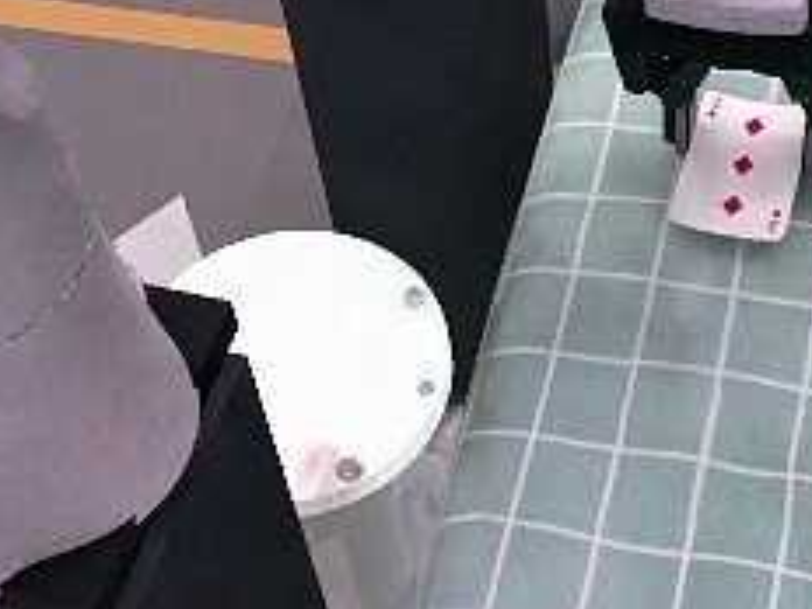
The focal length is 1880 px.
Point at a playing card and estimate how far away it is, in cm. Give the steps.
Pixel: (736, 180)
Edges: (686, 155), (797, 178)
Size in the image = √((797 - 686)² + (178 - 155)²) = 113 px
Physical size ≈ 5.4 cm
Distance = focal length × physical size / size in the image = 1880 × 5.4 / 113 = 89.8 cm
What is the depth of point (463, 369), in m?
1.544
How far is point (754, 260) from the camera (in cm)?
89.6
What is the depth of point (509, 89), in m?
1.316
